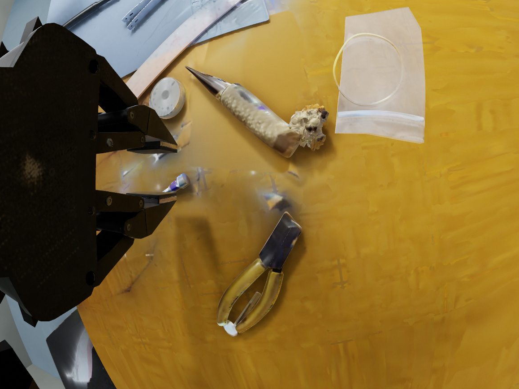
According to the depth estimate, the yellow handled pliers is 7.3 inches from the camera.
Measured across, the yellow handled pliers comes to 1.2 inches.
